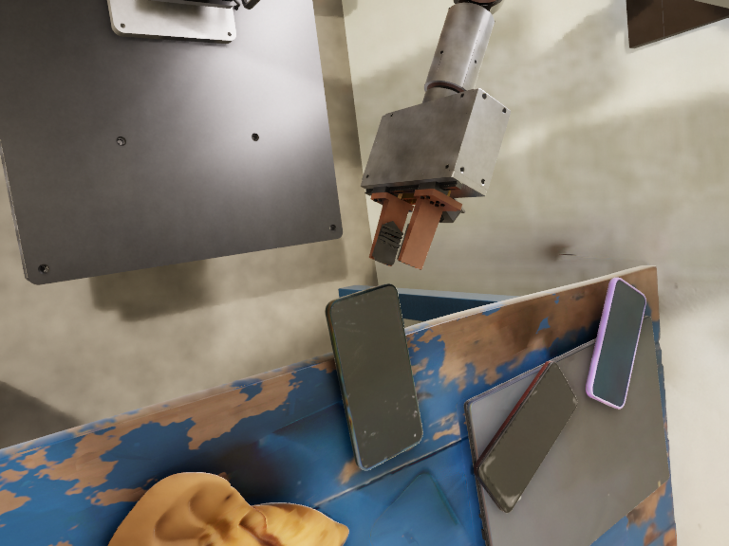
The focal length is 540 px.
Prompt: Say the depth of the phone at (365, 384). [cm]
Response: The camera is 50.3 cm from the phone at (365, 384).

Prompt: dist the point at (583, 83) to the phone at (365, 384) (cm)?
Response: 66.0 cm

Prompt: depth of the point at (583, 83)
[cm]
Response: Close to 88.2 cm.

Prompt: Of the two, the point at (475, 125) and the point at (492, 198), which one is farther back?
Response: The point at (492, 198) is more distant.

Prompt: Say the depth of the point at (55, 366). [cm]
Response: Estimated at 103.5 cm.

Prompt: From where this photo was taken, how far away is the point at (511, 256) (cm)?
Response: The camera is 106.7 cm from the point at (511, 256).

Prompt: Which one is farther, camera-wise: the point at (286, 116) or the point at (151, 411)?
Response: The more distant is the point at (286, 116).

